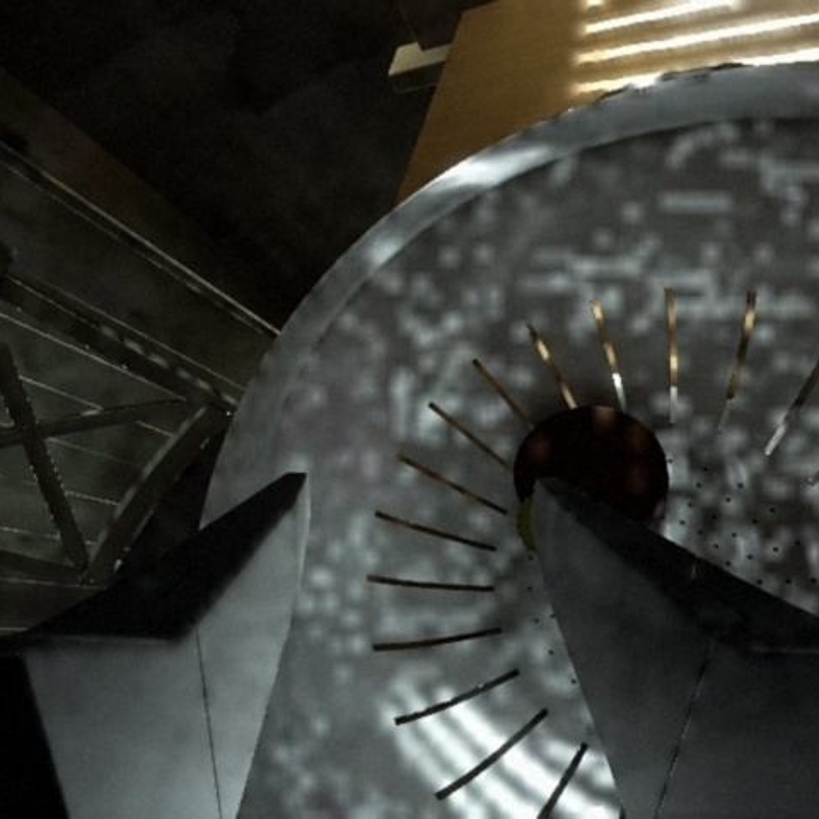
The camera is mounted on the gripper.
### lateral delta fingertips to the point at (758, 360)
Right: 142 mm

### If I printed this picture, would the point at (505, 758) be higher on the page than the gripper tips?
No

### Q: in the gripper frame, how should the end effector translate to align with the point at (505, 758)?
Right: 41 mm, down: 159 mm

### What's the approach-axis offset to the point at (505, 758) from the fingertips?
62 mm

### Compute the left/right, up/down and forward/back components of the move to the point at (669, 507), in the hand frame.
Right: 121 mm, down: 79 mm, forward: 123 mm

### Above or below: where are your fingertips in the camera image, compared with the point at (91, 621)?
Above

